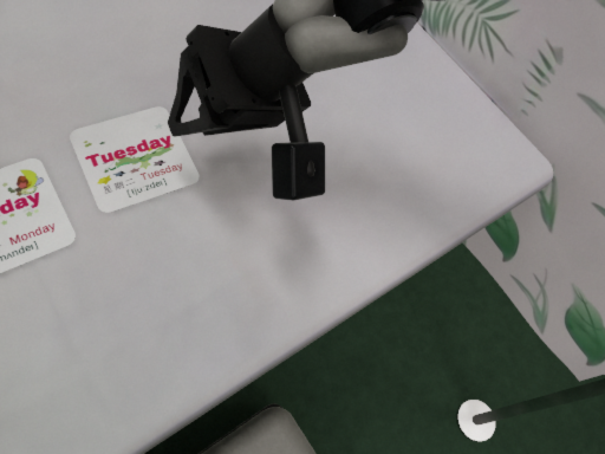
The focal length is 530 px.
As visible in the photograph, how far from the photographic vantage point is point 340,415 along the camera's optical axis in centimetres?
116.2

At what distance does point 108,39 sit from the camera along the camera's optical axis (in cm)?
57.5

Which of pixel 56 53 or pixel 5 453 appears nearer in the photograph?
pixel 5 453

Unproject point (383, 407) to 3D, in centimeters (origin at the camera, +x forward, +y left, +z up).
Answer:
(118.6, -18.2, -40.5)

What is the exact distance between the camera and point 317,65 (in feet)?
1.22

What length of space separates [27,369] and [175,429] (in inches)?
4.93

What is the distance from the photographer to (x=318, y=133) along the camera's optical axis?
568 millimetres

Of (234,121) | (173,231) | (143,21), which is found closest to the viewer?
(234,121)

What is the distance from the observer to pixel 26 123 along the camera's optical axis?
512 mm

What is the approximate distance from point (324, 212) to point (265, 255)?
0.08 meters

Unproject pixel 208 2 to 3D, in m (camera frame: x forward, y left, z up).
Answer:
(0.626, 0.111, 0.265)

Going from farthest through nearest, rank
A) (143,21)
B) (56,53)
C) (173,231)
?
(143,21), (56,53), (173,231)

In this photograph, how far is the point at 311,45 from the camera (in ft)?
1.19

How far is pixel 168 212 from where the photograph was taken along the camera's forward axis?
49.6 centimetres

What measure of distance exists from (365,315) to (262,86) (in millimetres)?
956

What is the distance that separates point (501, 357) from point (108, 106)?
110.7cm

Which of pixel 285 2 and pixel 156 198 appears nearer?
pixel 285 2

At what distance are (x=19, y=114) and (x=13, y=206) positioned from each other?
0.10m

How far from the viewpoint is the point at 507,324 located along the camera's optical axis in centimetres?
133.1

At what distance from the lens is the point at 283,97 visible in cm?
39.6

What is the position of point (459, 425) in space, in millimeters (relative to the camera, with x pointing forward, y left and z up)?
(1189, -353, -446)

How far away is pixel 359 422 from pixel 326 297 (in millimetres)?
776

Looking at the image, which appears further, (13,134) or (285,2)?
(13,134)
